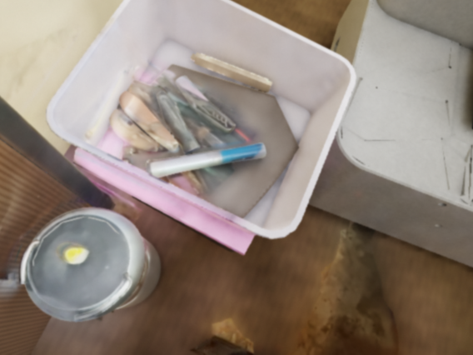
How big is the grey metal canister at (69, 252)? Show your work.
Real span ≈ 10.0 cm
Opposite edges: (47, 230), (111, 294)
Apparent span = √((111 − 47)² + (294 − 230)²) = 91 px
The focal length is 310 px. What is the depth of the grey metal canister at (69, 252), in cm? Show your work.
Distance = focal length × real span ÷ apparent span = 310 × 10.0 ÷ 91 = 34.1 cm
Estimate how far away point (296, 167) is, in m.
0.42
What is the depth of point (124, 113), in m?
0.45
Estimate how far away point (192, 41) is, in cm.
49.7
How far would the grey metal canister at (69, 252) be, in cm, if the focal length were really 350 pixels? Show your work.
Distance = focal length × real span ÷ apparent span = 350 × 10.0 ÷ 91 = 38.5 cm
